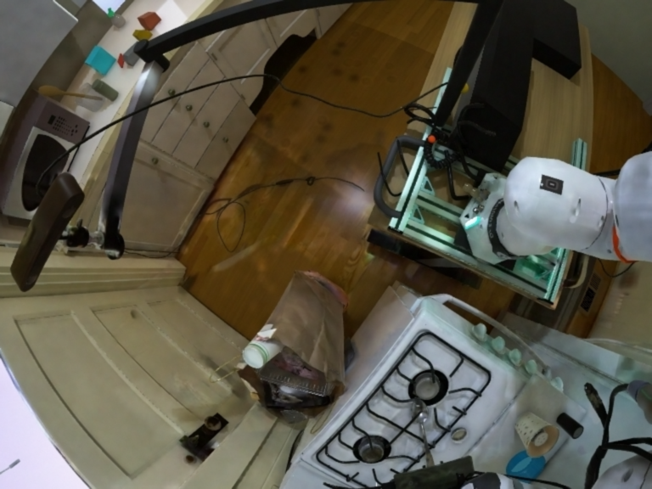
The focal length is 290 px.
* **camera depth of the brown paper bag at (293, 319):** 748 mm.
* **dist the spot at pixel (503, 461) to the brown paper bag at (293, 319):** 724 mm.
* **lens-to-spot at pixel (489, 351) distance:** 595 mm.
